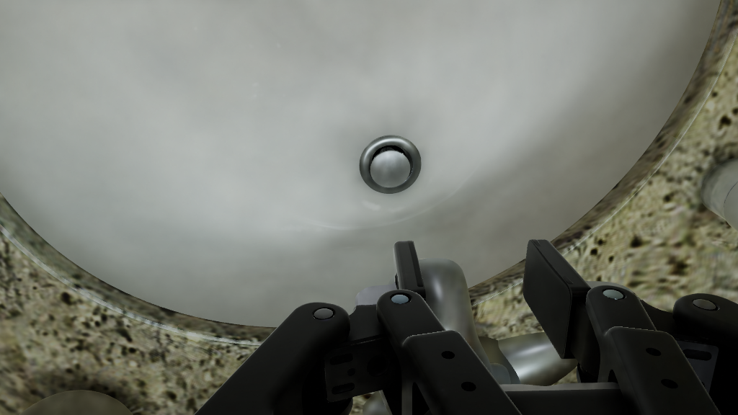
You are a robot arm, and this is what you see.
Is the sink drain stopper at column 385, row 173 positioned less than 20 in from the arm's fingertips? Yes.
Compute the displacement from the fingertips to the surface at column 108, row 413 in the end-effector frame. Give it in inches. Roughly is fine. left 8; down 6; forward 4
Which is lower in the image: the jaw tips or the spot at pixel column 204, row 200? The jaw tips.
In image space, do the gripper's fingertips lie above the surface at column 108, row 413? Yes.
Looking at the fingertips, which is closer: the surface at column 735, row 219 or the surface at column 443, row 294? surface at column 443, row 294
